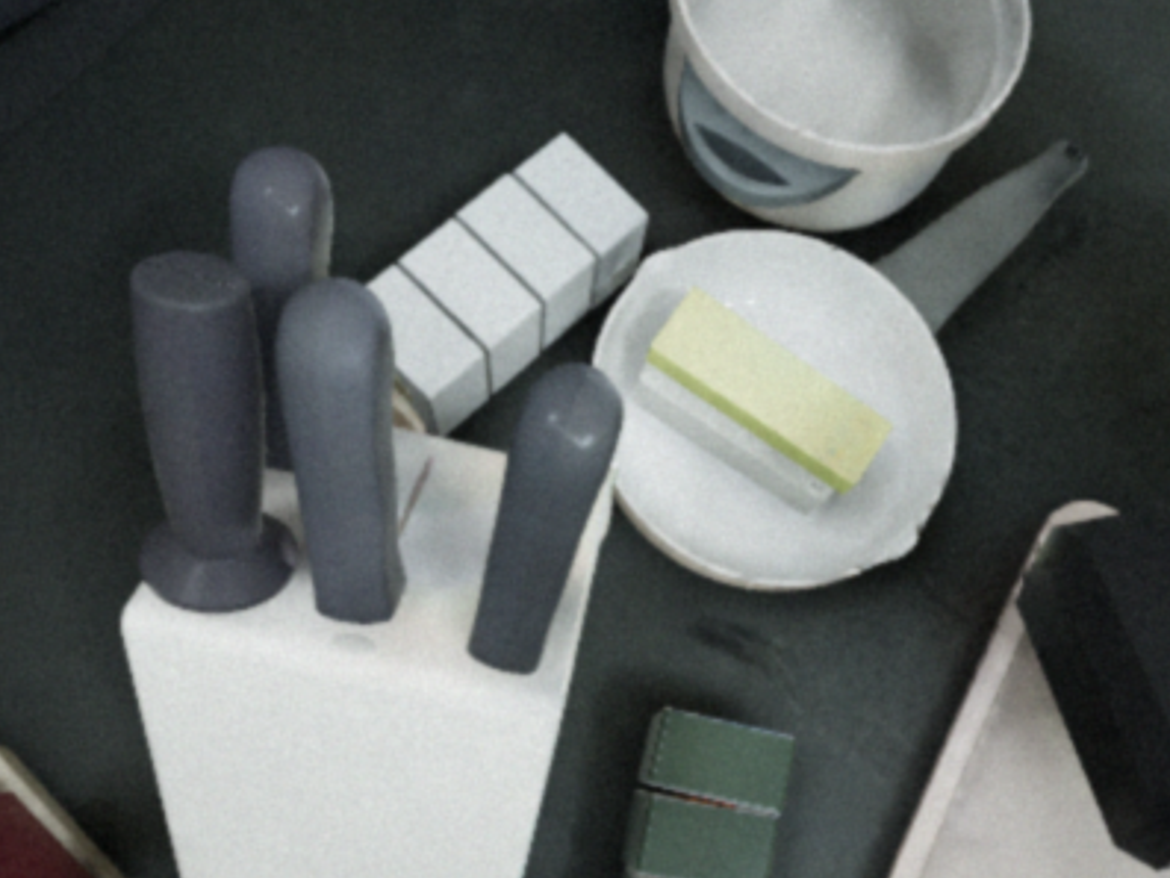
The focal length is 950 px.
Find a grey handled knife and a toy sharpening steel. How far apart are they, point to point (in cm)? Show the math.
Grey handled knife: at (537, 567), depth ≈ 14.1 cm
Toy sharpening steel: at (225, 372), depth ≈ 13.0 cm
Offset across the image ≈ 4.9 cm
Depth offset = 14.1 - 13.0 = 1.1 cm
Distance = √(offset across the image² + depth offset²) = √(4.9² + 1.1²) = 5.0 cm
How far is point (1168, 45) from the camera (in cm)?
39.1
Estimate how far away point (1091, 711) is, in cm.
16.8
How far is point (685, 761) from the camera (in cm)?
25.9
